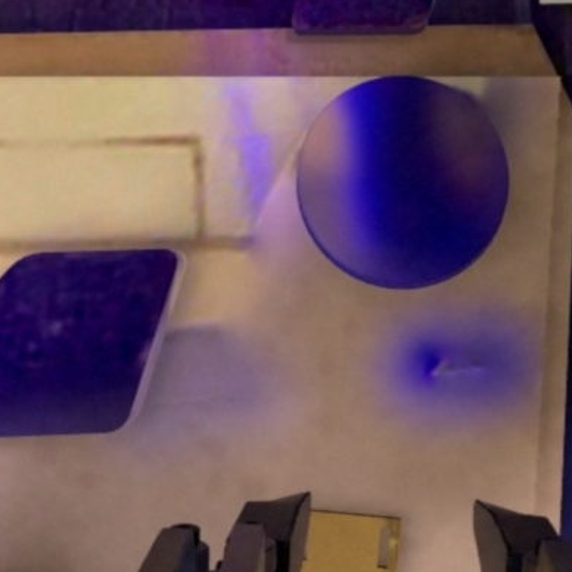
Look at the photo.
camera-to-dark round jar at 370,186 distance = 24.5 centimeters
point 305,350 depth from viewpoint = 28.3 centimeters
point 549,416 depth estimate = 27.9 centimeters
